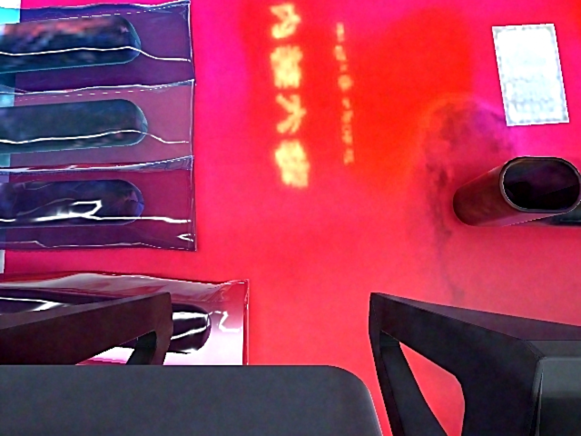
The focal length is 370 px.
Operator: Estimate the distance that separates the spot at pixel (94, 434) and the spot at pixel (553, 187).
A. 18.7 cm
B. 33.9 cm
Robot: A
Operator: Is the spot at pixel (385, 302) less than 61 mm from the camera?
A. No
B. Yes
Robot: A
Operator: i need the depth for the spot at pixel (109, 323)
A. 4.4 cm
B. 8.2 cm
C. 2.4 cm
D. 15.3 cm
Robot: B
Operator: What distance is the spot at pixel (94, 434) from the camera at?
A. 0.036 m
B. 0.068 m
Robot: A
